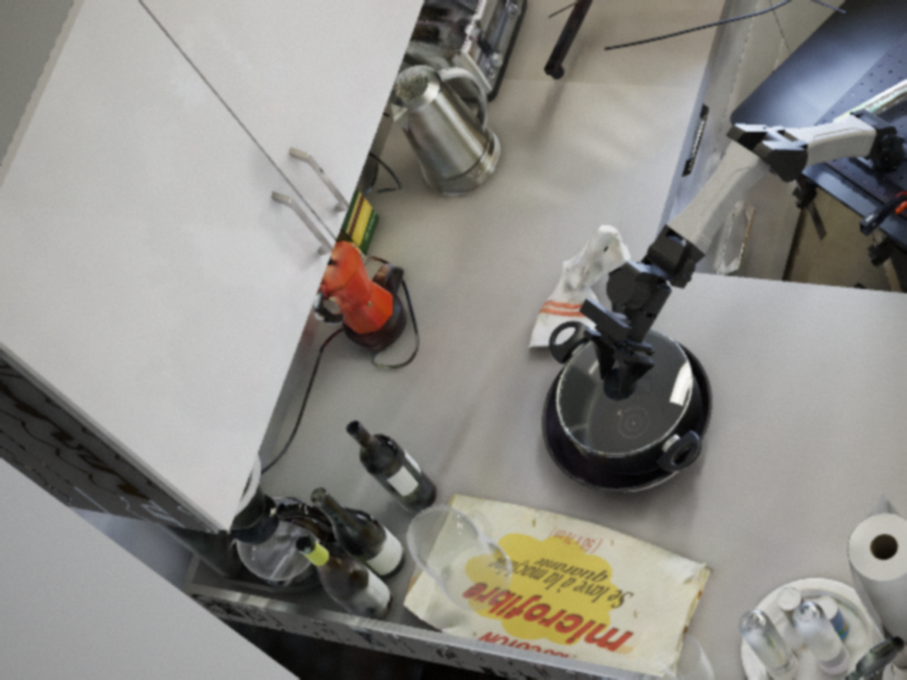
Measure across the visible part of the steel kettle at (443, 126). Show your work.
Actual span ≈ 18.3 cm
Edge pixels: (409, 144), (488, 104)
Span in the image = sqrt((488 - 409)^2 + (144 - 104)^2) = 89 px
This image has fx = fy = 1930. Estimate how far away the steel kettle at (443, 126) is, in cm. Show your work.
Distance from the camera = focal length * actual span / span in the image = 1930 * 18.3 / 89 = 396.8 cm
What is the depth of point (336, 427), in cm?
369.2
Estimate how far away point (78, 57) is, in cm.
260.8
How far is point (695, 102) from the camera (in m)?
3.739
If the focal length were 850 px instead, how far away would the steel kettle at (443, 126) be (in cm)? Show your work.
Distance from the camera = focal length * actual span / span in the image = 850 * 18.3 / 89 = 174.8 cm
